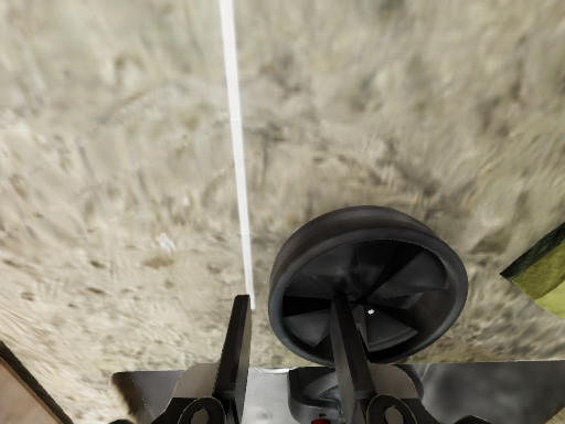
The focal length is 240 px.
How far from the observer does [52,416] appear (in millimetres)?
166

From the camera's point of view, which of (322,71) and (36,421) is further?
(36,421)

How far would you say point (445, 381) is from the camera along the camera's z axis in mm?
394

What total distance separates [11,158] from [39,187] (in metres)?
0.012

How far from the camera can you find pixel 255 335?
5.54 inches

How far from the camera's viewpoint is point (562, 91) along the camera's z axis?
8.3 centimetres

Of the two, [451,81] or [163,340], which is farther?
[163,340]

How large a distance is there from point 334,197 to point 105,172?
0.091 metres

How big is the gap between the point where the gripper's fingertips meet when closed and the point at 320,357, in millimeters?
35

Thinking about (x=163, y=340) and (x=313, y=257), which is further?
(x=163, y=340)

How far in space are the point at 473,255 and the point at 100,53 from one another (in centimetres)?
17.1

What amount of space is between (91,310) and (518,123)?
8.27 inches

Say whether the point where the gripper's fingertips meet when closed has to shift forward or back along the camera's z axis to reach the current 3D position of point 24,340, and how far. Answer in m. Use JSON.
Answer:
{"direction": "forward", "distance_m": 0.030}

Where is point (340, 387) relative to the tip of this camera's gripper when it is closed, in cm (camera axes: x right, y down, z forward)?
(1.7, 2.0, -2.0)

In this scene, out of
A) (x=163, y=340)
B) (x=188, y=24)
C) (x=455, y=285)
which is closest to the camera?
(x=188, y=24)

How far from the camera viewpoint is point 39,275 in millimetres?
115

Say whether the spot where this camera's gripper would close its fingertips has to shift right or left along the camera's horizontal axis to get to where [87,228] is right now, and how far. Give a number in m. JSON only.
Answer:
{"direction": "left", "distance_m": 0.088}

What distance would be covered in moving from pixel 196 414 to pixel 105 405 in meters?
0.179

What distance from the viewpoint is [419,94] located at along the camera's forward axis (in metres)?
0.082

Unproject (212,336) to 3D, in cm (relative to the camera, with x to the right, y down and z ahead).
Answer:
(-4.1, 7.3, 14.0)

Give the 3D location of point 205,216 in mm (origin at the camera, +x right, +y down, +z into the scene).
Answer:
(-33, 2, 102)

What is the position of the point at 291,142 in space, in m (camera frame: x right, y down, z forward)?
(0.003, -0.026, 0.089)

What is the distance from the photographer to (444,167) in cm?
9.5

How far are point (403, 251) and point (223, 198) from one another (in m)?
0.079

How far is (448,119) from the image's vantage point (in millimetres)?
86

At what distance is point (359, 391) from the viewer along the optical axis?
0.225 ft

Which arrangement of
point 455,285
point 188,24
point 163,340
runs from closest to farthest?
point 188,24 → point 455,285 → point 163,340
